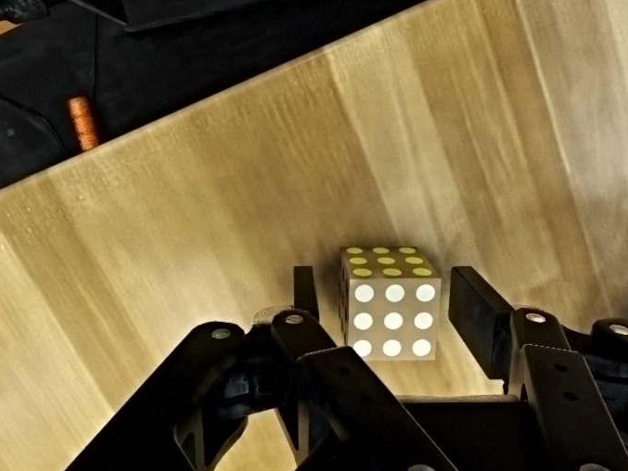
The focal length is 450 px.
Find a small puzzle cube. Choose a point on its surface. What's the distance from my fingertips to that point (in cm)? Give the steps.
Where the fingertips would meet: at (380, 287), depth ≈ 16.6 cm
Small puzzle cube: at (401, 323), depth ≈ 14.4 cm
Ahead = object depth - fingertip depth = 14.4 - 16.6 = -2.2 cm
Right of the fingertips ≈ 0.3 cm
Down from the fingertips ≈ 0.7 cm
Straight-line distance = √(ahead² + right² + down²) = √((-2.2)² + 0.3² + 0.7²) = 2.3 cm
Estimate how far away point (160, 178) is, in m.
0.162
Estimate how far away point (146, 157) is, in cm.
16.0
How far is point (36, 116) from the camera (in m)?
0.871
